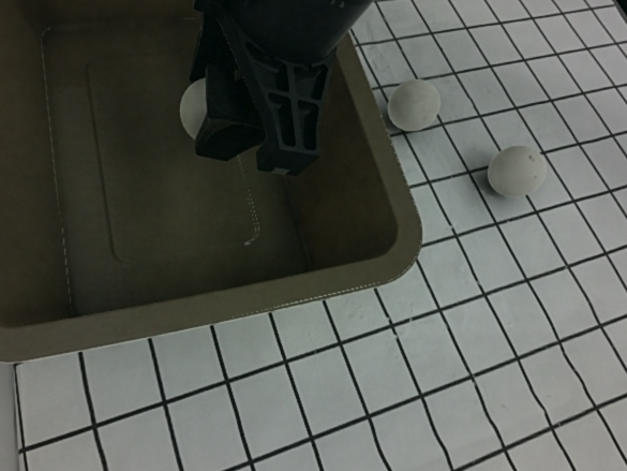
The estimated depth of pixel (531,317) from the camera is 34.7 cm.
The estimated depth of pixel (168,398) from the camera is 25.8 cm.
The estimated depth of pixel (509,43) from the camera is 46.4 cm.
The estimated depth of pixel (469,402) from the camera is 30.8 cm.
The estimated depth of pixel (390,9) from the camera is 44.3 cm.
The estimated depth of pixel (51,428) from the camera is 23.4 cm.
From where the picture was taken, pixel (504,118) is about 42.1 cm away.
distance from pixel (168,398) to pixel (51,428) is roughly 6.6 cm
